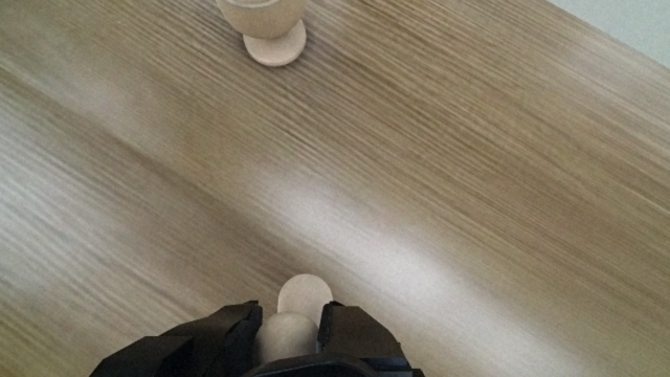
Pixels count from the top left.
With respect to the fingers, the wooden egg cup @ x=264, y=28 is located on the left.
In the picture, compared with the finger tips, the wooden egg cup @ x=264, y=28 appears higher.
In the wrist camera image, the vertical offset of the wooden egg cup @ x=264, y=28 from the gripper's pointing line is 13.6 cm up.
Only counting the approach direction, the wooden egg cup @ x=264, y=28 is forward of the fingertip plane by 4.1 cm.
